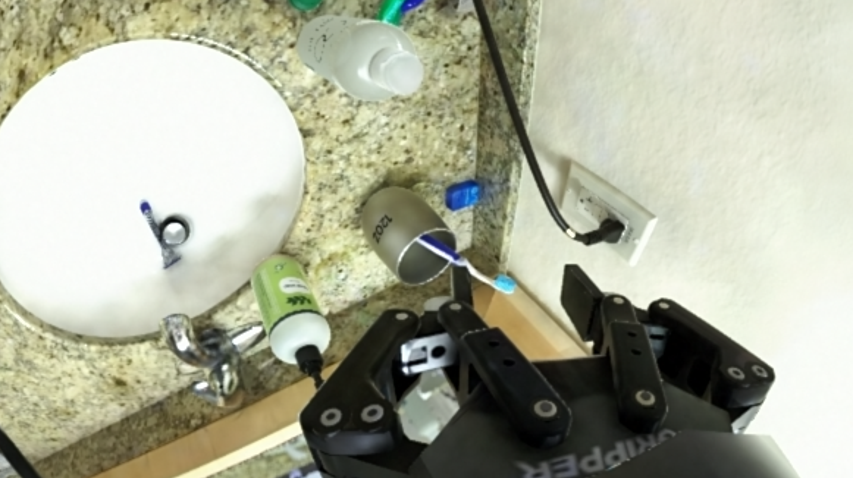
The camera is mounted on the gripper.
how much to move the arm left or right and up or down so it lines up with the soap bottle at <301, 323>
left: 17.3 cm, down: 10.8 cm
Distance and direction, both horizontal and vertical, from the gripper's aim to point <787, 258>?
right: 24.1 cm, up: 0.4 cm
Is the cup at <389, 235> less than 10 cm from the gripper's fingertips?
nope
